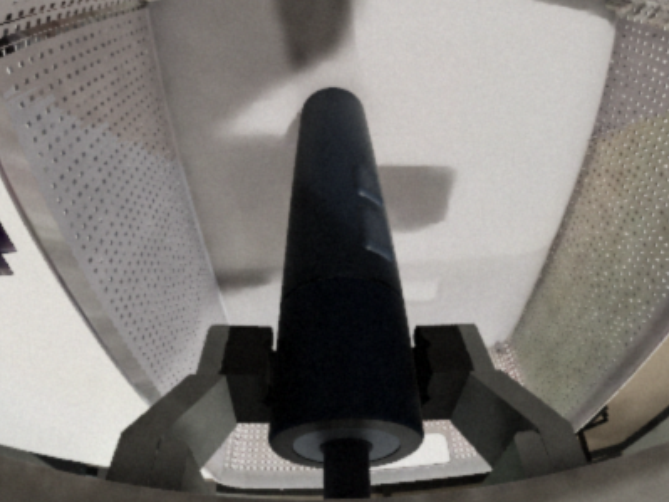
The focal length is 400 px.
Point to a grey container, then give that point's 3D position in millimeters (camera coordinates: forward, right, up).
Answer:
(202, 177), at (230, -79, 45)

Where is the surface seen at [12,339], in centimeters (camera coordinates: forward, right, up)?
(34.9, -36.7, -9.7)

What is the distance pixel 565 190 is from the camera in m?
0.246

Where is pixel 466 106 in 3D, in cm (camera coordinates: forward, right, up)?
(20.7, 7.4, 8.0)

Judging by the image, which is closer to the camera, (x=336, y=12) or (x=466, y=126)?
(x=336, y=12)

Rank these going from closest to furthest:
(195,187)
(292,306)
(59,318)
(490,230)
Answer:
1. (292,306)
2. (195,187)
3. (490,230)
4. (59,318)

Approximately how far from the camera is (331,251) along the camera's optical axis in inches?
4.00

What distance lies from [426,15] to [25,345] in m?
0.488

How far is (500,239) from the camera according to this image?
0.275 metres

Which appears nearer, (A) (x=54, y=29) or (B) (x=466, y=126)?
(A) (x=54, y=29)

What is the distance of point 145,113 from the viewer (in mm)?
175

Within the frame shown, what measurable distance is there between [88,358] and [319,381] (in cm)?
40.8

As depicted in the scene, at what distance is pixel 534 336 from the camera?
315 millimetres

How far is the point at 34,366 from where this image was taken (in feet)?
1.272

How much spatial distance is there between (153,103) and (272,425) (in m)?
0.174

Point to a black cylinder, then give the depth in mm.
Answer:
(336, 244), 103 mm

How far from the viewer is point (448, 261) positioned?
287mm

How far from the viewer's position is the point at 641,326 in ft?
0.607

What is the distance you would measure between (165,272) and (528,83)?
22.7 cm
